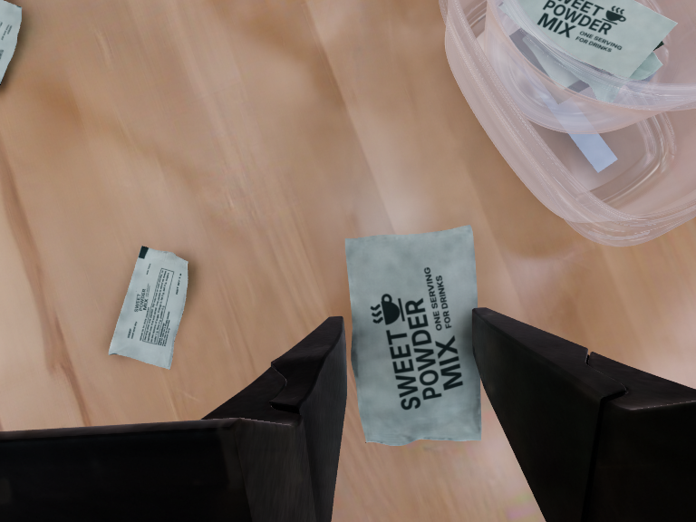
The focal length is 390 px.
Figure out whether the spot at pixel column 289, row 194 or the sweetener packet @ column 417, row 369 is nearer the camera. Answer: sweetener packet @ column 417, row 369
Please determine whether the spot at pixel column 542, row 445 is closer to the camera than the spot at pixel column 622, row 317. Answer yes or no. Answer: Yes
Along the viewing direction, how far away is the spot at pixel column 56, row 275, in millimetres? Number only. Answer: 213
Depth reading at the spot at pixel column 50, row 51, in millimetres? Number only. Answer: 221
Tell me the distance between the camera and the spot at pixel column 483, row 406. I need it in millimetres. Number only. Answer: 197
Could you tell me how far apart the spot at pixel column 483, row 406 and the sweetener packet @ column 417, row 369 really are, in millimetres? Number only. Answer: 115
In this photo, does the spot at pixel column 103, row 142 lie less than 130 mm from the point the shot was taken from? Answer yes or no. Answer: No
